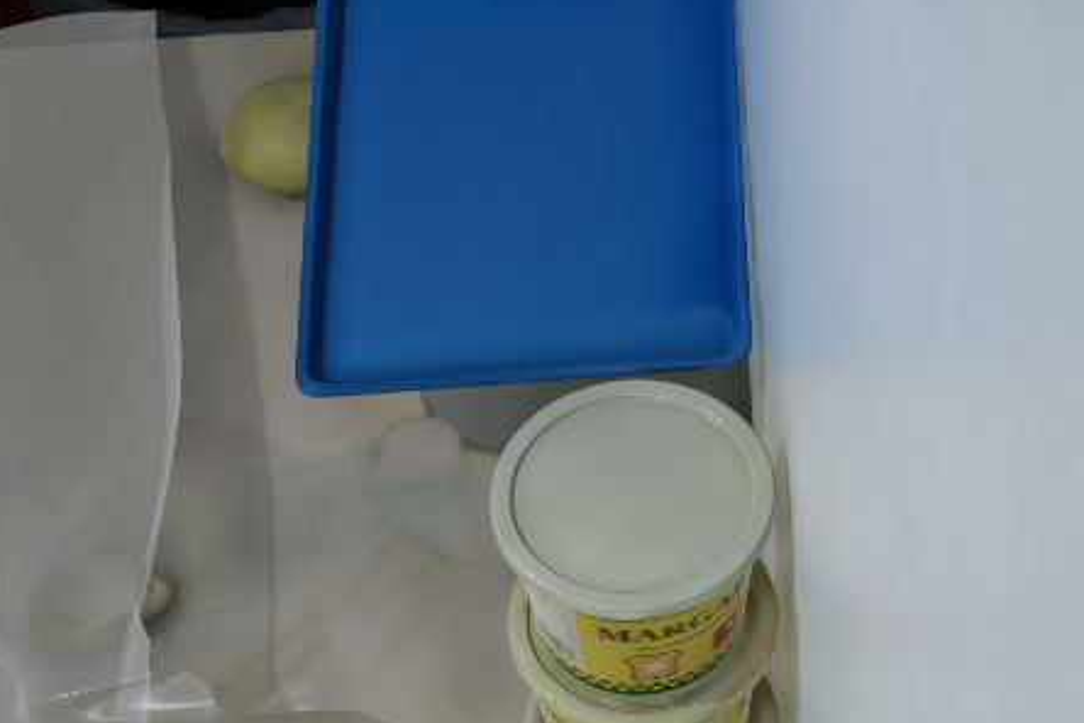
**Question:** Can the hand, opened 0.05 metres, get around the margarine tub at (609, 584)? (yes/no)
**Answer:** No.

